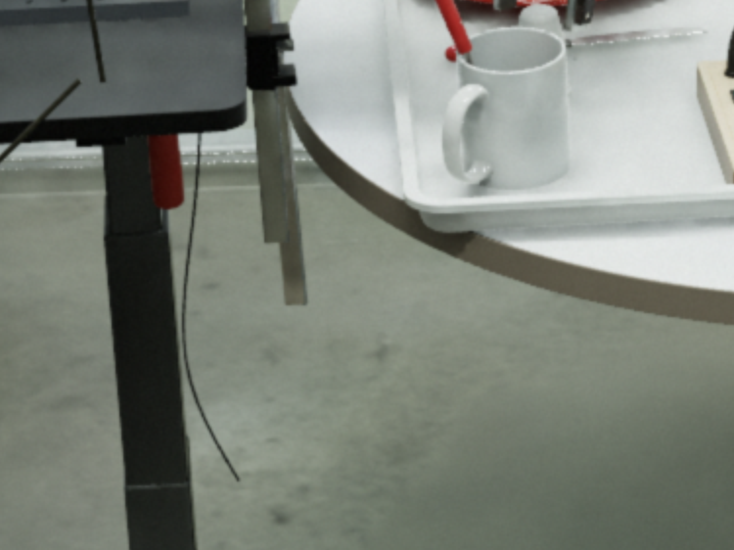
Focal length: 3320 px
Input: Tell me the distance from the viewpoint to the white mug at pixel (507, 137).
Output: 2.42 meters.
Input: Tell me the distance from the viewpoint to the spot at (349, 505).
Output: 3.45 meters.
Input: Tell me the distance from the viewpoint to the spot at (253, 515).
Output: 3.44 meters.
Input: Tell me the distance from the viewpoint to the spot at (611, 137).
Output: 2.50 meters.
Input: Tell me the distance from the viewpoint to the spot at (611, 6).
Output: 2.72 meters.
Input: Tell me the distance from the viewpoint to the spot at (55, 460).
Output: 3.56 meters.
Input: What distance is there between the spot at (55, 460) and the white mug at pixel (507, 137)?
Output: 1.25 meters.
